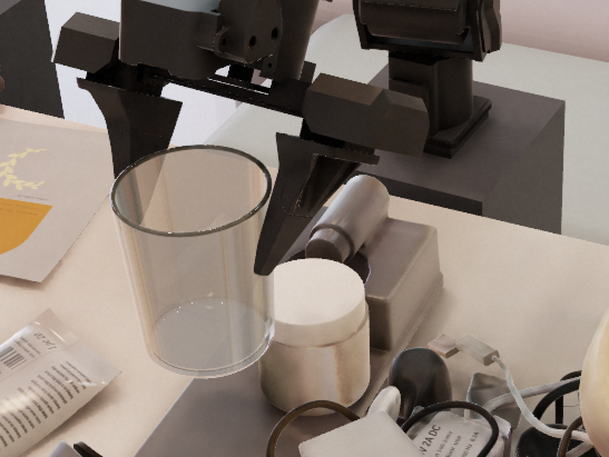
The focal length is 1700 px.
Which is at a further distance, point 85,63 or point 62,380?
point 62,380

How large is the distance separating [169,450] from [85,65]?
8.41 inches

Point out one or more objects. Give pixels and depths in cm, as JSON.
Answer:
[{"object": "clear glass cup", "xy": [225, 320], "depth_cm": 82.3}]

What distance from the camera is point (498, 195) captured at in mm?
1123

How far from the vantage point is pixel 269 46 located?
2.497ft

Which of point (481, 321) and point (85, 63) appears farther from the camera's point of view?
point (481, 321)

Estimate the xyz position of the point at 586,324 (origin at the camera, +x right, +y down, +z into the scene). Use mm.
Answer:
(164, 56, 986)

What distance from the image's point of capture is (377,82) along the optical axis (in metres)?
1.234

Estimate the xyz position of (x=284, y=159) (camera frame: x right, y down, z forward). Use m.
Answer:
(-0.009, -0.032, 0.792)

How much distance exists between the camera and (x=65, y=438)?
933mm

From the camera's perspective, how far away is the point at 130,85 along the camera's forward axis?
840 millimetres

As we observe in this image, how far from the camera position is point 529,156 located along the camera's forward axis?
1159mm

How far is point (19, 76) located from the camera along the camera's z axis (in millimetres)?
1400

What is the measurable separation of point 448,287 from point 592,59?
107.7 cm

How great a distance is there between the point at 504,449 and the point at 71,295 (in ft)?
1.052

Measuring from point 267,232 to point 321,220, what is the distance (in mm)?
170

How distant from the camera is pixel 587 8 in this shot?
2082 mm

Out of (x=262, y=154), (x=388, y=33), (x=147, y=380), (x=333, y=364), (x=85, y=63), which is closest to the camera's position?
(x=85, y=63)
